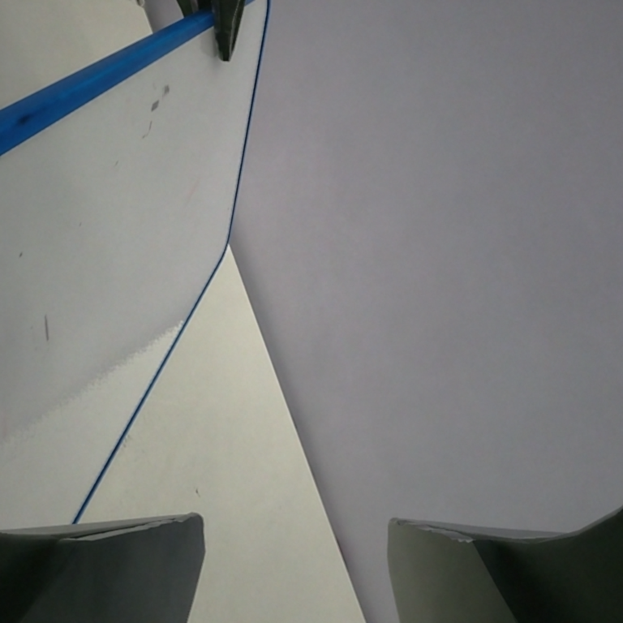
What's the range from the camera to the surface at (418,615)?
8.2cm
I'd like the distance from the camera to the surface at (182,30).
17.0cm
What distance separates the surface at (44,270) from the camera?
13.3cm
